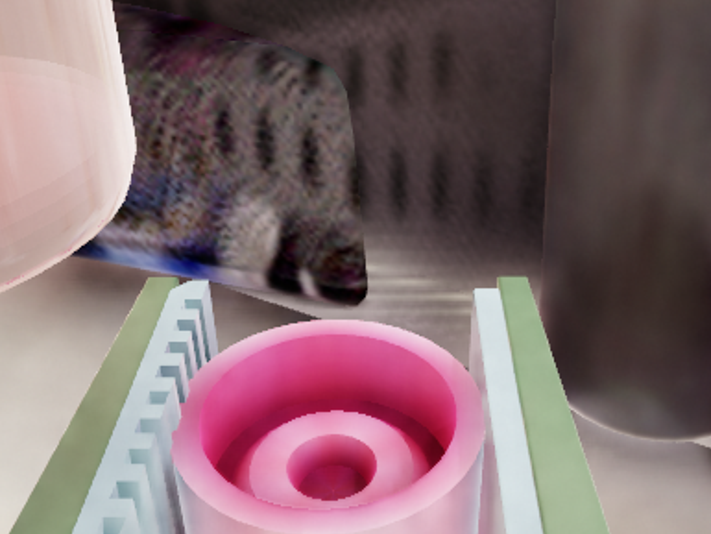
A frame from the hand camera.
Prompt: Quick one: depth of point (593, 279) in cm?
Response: 14.8

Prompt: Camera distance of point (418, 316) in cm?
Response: 18.9

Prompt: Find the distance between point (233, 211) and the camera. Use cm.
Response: 19.1

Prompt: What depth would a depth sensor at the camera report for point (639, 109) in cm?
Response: 12.6

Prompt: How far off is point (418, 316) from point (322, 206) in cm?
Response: 3.3

